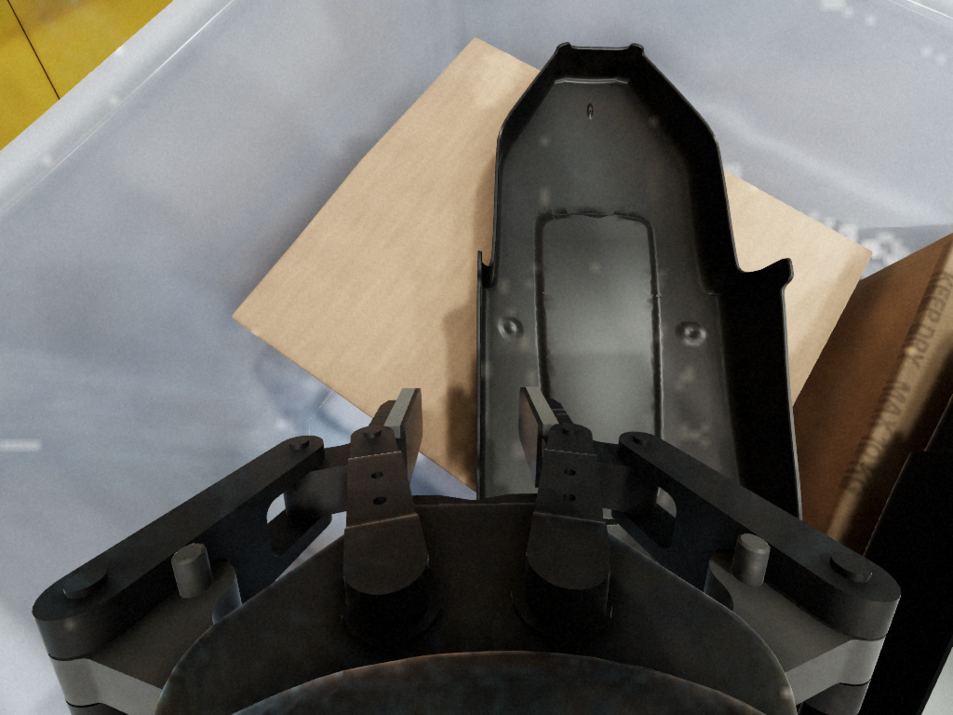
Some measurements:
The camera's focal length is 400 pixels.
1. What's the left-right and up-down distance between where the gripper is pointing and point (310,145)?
10.2 cm to the left and 12.6 cm up.
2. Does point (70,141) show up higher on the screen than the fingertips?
Yes.
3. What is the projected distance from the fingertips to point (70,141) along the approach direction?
4.4 cm.
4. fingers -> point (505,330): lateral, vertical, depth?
2.1 cm to the right, 1.7 cm up and 7.9 cm forward.
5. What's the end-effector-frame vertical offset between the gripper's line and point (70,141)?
10.5 cm up.
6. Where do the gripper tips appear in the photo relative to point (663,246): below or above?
Below.
